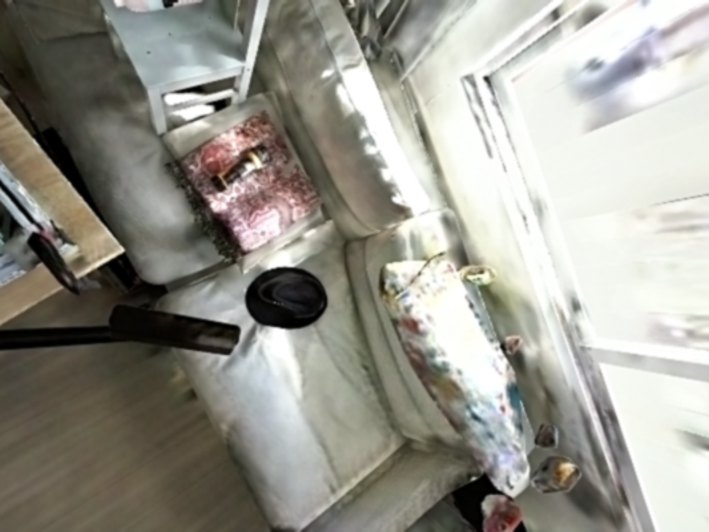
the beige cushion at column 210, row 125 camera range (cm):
108.4
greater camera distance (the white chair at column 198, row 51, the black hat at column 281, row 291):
black hat
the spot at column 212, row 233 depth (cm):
105.6
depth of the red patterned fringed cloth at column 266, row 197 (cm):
108.4
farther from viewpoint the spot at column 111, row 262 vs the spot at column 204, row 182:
spot at column 111, row 262
